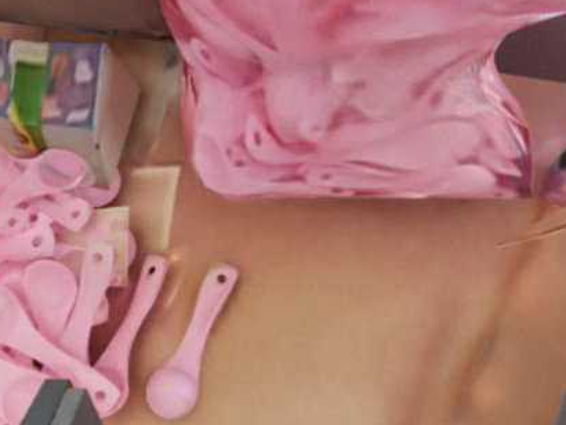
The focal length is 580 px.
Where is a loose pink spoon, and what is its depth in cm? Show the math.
Position in the image: (91, 297)
Opposite edges: (72, 355), (102, 240)
Apparent span = √((102 − 72)² + (355 − 240)²) = 119 px
Actual span ≈ 8.0 cm
Depth = focal length × actual span ÷ apparent span = 580 × 8.0 ÷ 119 = 39.0 cm
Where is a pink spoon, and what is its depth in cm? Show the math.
Position in the image: (57, 302)
Opposite edges: (39, 260), (66, 326)
Apparent span = √((66 − 39)² + (326 − 260)²) = 71 px
Actual span ≈ 4.6 cm
Depth = focal length × actual span ÷ apparent span = 580 × 4.6 ÷ 71 = 37.6 cm
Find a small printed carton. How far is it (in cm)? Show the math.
Position in the image: (77, 127)
Opposite edges: (56, 175), (64, 42)
Apparent span = √((64 − 56)² + (175 − 42)²) = 133 px
Actual span ≈ 8.9 cm
Depth = focal length × actual span ÷ apparent span = 580 × 8.9 ÷ 133 = 38.8 cm
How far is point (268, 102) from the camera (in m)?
0.310
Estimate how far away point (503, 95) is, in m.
0.314
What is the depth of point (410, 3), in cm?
24.1
